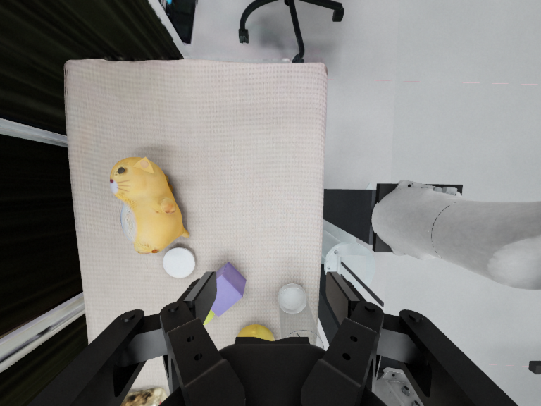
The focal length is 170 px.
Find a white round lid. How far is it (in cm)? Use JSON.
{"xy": [184, 261], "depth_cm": 42.0}
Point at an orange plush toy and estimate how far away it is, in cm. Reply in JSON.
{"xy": [148, 222], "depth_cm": 32.5}
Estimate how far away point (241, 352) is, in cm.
6.6
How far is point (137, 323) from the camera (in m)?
0.08
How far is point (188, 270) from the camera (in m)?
0.42
